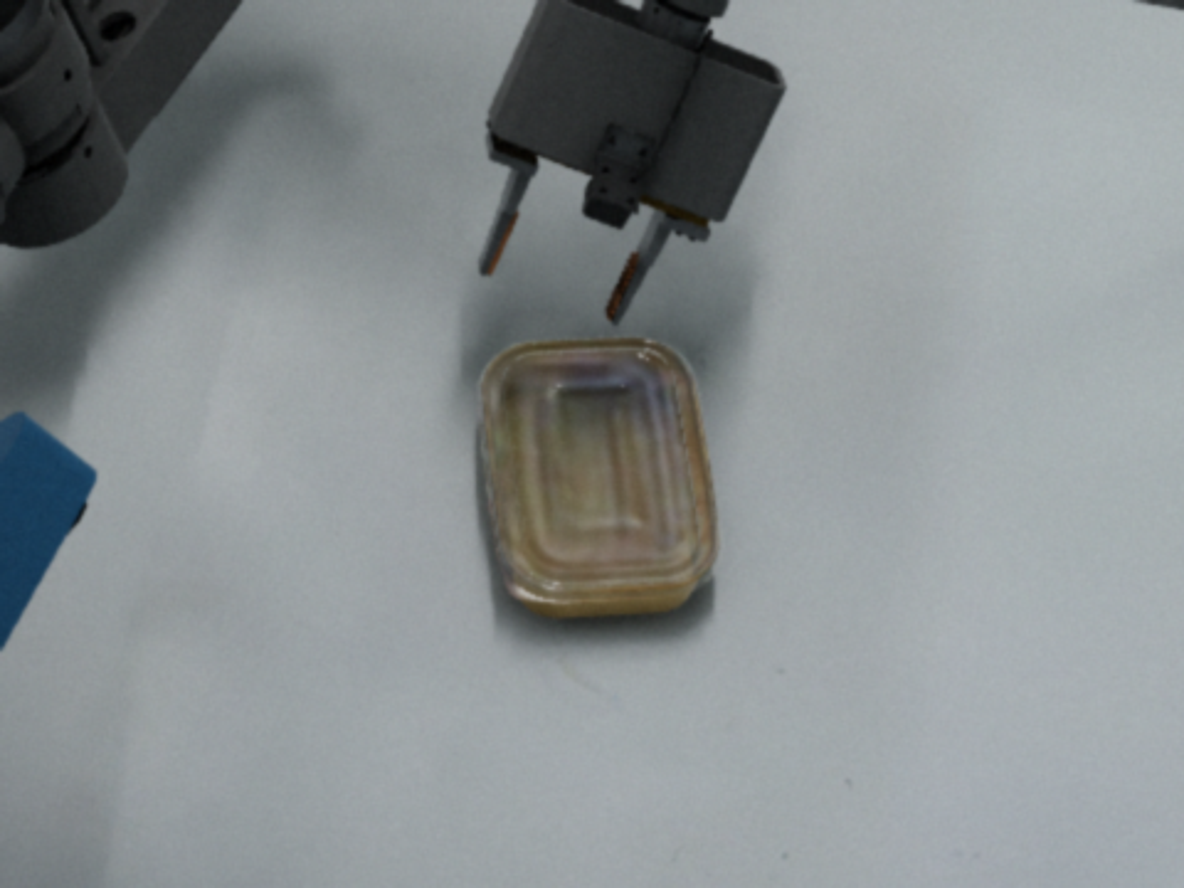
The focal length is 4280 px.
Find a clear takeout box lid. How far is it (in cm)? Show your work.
Position in the image: (588, 504)
Opposite edges: (486, 483), (710, 455)
Span in pixels = √((710 - 486)² + (483 - 455)²) = 226 px
Real span ≈ 12.5 cm
Distance from the camera = focal length · real span / span in pixels = 4280 · 12.5 / 226 = 236.7 cm
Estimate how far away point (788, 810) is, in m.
2.278
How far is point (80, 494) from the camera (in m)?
1.830
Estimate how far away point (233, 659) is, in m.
2.283
